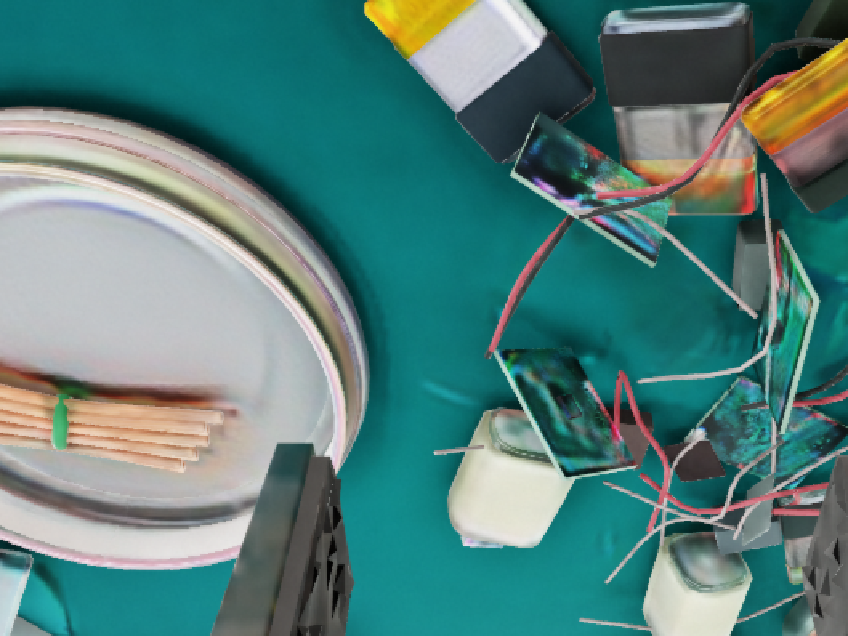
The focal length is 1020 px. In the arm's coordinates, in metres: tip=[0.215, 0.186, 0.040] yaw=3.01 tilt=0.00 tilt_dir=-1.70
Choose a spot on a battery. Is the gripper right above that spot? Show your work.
Battery: at (520, 74)
Where the gripper would land: (567, 232)
Error right in the image ≈ -0.007 m
Error up in the image ≈ 0.028 m
Image right, in the arm's axes = (cos(yaw), sin(yaw)) = (cos(3.01), sin(3.01)) = (-0.991, 0.131)
Image up, in the arm's axes = (-sin(yaw), cos(yaw)) = (-0.131, -0.991)
Move = error right × image right + error up × image up = -0.007 × (-0.991, 0.131) + 0.028 × (-0.131, -0.991) = (0.003, -0.029) m
Goal = tip + move = (0.215, 0.186) + (0.003, -0.029) = (0.218, 0.157) m
Distance to move = √(0.003² + (-0.029)²) = 0.029 m
Lined up (within 0.02 m)? 0.029 ≥ 0.02, so no
